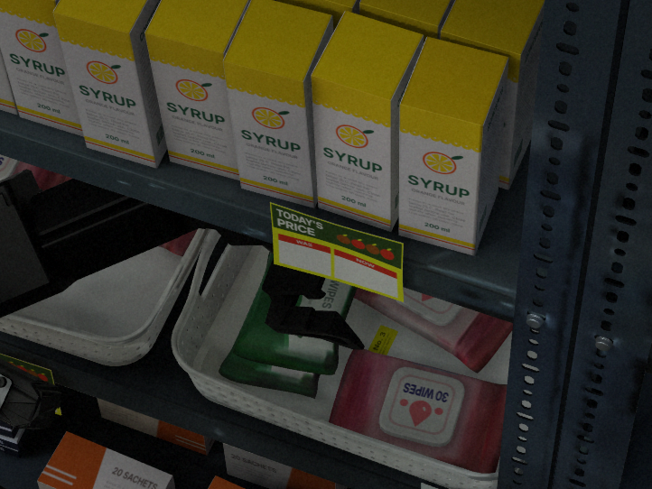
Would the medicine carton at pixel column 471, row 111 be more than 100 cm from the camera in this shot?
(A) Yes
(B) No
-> (A) Yes
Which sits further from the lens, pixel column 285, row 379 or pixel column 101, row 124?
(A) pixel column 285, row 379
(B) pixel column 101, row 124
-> (A) pixel column 285, row 379
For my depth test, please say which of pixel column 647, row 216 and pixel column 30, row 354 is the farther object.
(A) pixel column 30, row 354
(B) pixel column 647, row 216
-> (A) pixel column 30, row 354
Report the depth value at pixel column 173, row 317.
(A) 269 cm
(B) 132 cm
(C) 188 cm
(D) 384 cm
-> (C) 188 cm
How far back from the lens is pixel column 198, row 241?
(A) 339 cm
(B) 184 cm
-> (B) 184 cm
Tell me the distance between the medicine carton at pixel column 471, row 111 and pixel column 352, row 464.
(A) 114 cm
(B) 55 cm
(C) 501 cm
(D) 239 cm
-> (B) 55 cm
